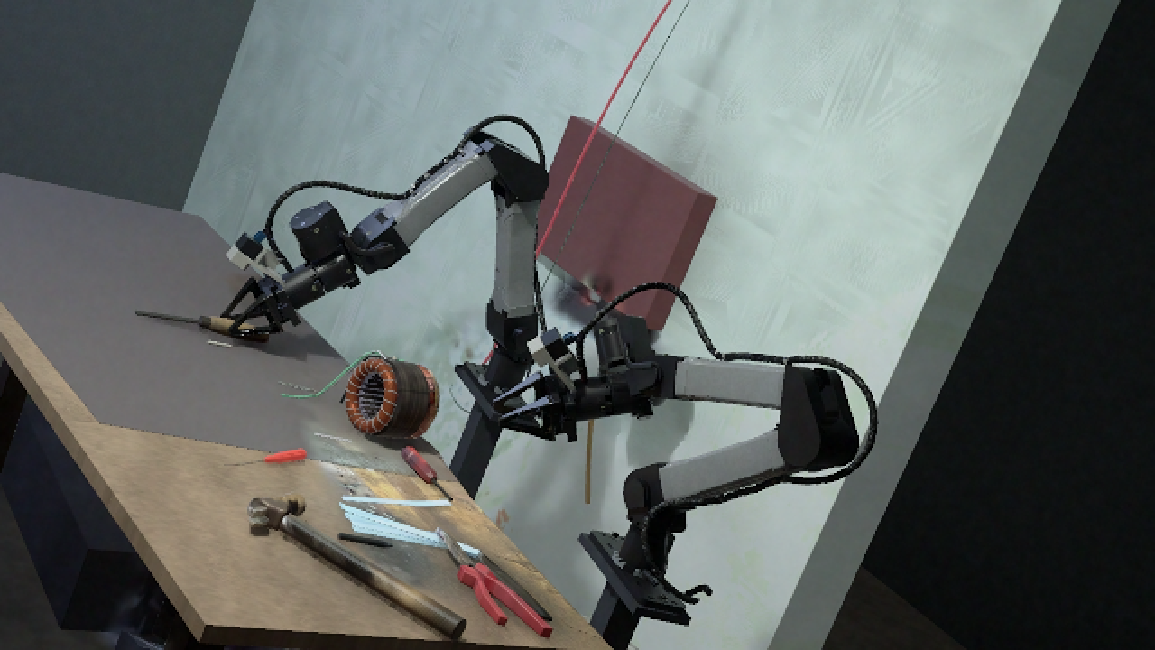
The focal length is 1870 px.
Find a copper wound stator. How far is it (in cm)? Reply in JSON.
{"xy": [403, 392], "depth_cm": 258.0}
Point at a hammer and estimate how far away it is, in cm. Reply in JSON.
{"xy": [414, 600], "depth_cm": 209.8}
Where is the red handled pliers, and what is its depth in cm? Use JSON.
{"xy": [470, 576], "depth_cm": 224.6}
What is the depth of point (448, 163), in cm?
284.1
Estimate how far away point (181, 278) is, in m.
2.98
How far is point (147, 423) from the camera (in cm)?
234.8
